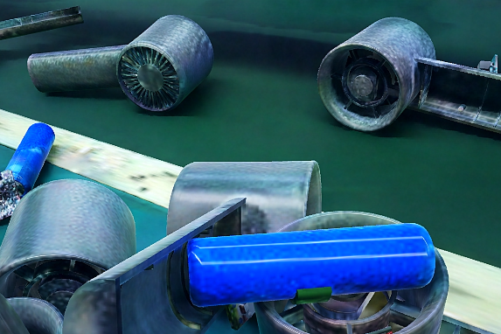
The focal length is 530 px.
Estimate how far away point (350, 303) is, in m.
0.147
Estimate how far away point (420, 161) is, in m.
0.286
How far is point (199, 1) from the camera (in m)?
0.600
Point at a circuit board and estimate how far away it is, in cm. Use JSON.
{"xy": [2, 184], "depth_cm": 28.9}
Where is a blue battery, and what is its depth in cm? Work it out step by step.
Pixel: (239, 278)
Opposite edges: (188, 275), (435, 257)
Size in the image = √((435 - 188)² + (275 - 257)²) = 248 px
Physical size ≈ 6.2 cm
Distance = focal length × physical size / size in the image = 530 × 6.2 / 248 = 13.2 cm
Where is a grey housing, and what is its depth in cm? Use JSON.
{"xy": [153, 74], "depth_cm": 35.7}
